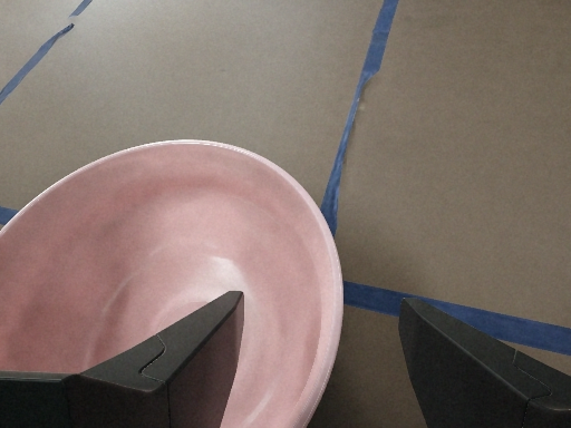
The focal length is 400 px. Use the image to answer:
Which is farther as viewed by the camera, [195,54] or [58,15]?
[58,15]

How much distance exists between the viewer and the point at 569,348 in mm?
143

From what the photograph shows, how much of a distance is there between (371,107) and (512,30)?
0.103 meters

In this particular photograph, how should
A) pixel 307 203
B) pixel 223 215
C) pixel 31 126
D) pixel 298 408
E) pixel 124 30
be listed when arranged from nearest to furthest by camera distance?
pixel 298 408 < pixel 307 203 < pixel 223 215 < pixel 31 126 < pixel 124 30

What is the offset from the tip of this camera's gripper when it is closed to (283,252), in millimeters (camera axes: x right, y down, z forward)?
(-11, -13, 41)

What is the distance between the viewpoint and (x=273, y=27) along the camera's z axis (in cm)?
27.6

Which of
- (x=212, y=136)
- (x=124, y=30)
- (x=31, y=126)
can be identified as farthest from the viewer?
(x=124, y=30)

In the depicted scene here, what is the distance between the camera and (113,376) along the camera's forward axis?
61 mm

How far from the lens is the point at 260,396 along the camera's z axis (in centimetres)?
14.0

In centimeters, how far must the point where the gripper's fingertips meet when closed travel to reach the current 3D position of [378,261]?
6.8

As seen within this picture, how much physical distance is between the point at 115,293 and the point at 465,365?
140mm

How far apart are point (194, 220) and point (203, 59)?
5.73 inches

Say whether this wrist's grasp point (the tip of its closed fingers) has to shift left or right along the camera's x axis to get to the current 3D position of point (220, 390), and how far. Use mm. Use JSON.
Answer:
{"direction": "left", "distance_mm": 24}

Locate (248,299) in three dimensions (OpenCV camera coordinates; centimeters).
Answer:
(-1.5, 3.5, 16.3)

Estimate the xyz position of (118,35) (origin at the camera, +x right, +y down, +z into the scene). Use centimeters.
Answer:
(-12.5, -13.4, 29.9)

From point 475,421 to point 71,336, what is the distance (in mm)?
143

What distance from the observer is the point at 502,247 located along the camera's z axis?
0.548 ft

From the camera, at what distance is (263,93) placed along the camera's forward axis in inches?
9.47

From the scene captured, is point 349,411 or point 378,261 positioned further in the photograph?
point 378,261

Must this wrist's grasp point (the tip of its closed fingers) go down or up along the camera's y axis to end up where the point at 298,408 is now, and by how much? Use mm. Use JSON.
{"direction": "down", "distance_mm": 20}

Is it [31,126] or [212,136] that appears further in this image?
[31,126]

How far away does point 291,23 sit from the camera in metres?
0.275

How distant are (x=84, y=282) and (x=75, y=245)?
0.051ft

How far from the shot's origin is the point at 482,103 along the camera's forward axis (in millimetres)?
212

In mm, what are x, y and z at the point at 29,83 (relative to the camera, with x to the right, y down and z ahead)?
(-181, -93, 282)

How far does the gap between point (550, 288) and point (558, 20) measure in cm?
17.6

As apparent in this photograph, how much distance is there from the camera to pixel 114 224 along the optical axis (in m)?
0.163
